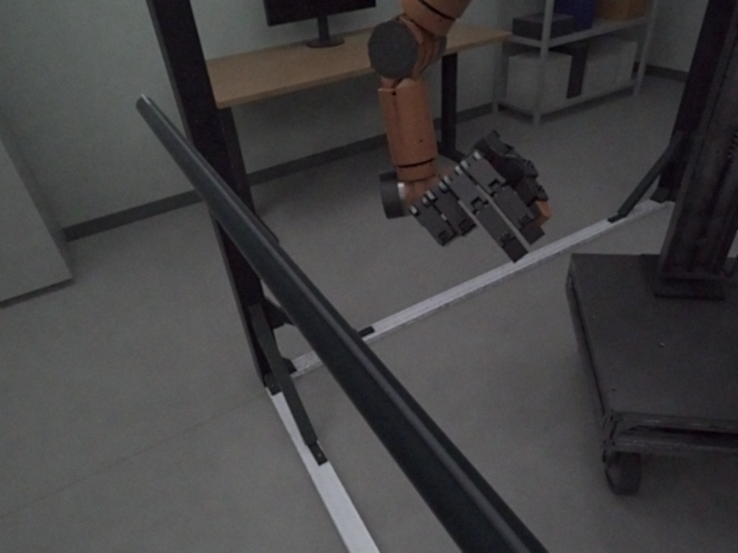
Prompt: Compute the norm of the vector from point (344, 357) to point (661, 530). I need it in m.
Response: 1.24 metres

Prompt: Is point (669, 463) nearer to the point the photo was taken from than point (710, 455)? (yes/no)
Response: No

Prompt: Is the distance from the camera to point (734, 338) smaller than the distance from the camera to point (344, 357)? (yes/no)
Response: No

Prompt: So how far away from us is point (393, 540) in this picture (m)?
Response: 1.29 metres

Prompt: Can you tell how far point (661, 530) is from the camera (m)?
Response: 1.26 metres

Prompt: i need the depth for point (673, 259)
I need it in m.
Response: 1.32 metres

